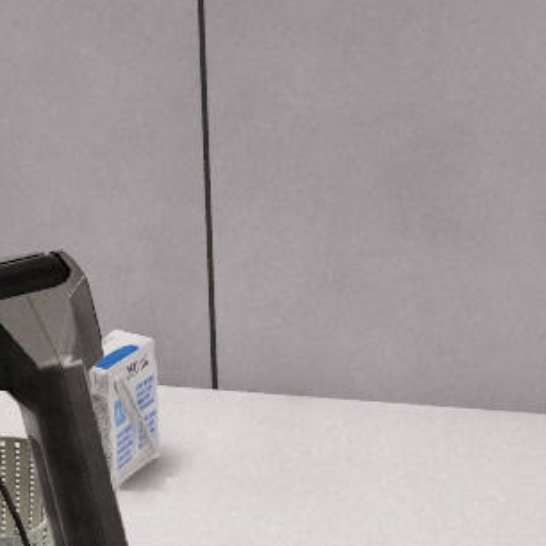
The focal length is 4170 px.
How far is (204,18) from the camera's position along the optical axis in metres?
3.273

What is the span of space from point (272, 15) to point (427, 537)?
1.394 ft

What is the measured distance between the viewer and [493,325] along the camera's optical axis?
3349 mm

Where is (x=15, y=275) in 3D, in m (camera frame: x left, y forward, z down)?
(0.171, 2.765, 0.002)

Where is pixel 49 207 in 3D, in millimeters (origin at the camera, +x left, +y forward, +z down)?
(182, 3383, -53)

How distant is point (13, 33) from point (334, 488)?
0.442m

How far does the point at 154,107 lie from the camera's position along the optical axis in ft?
10.888

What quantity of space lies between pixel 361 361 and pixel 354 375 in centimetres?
1.5

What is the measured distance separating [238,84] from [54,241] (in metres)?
0.220

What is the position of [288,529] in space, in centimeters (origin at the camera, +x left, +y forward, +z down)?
(-1.2, 323.5, 19.9)

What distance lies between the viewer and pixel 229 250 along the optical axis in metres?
3.367

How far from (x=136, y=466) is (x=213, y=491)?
2.77 inches

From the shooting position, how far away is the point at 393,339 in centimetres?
337.4

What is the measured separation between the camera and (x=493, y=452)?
332.6 centimetres

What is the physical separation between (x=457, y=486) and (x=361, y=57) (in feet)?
1.132

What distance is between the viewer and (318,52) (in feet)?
10.712

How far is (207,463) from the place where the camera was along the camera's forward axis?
332.7 cm

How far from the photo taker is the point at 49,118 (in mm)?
3343
